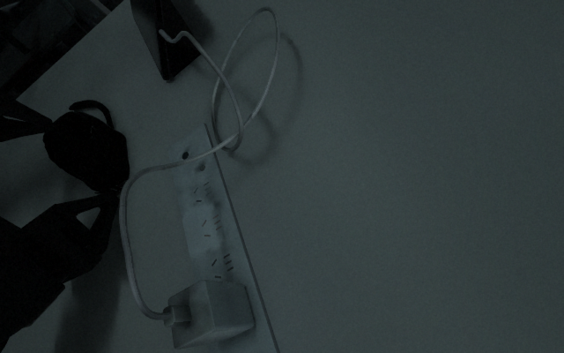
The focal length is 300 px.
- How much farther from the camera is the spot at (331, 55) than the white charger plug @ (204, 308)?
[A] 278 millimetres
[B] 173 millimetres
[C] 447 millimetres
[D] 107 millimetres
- D
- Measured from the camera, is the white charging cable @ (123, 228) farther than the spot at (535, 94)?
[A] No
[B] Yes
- A
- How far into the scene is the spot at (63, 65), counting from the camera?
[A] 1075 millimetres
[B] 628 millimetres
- B
